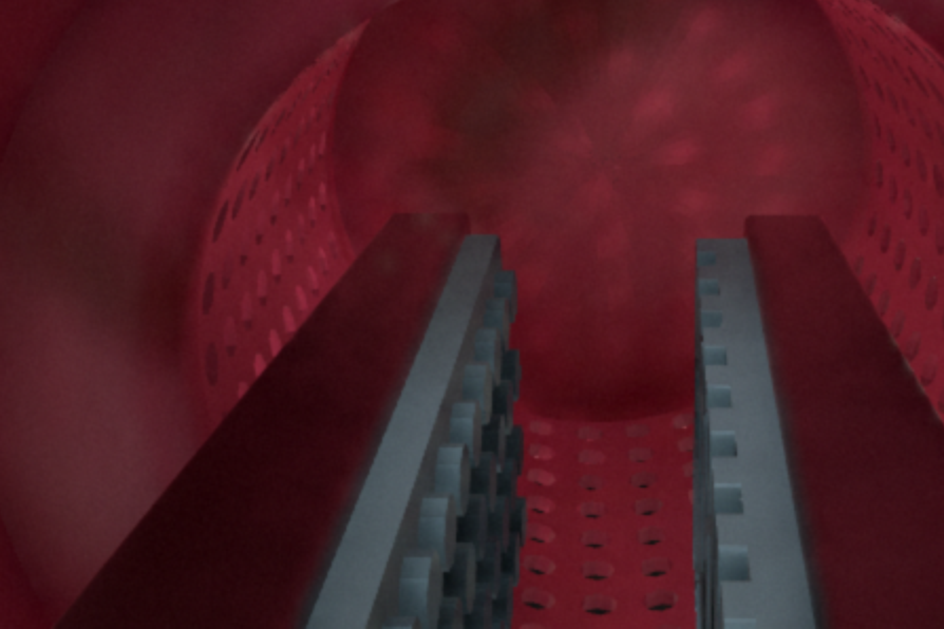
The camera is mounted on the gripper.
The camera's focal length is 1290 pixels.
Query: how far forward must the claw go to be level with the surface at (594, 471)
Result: 0.041 meters ahead.
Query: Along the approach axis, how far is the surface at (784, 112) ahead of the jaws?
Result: 0.057 meters ahead.
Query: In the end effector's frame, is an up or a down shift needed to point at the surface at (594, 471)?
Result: The gripper should go down.
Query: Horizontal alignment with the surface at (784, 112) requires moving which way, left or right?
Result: Right, as far as I can tell.
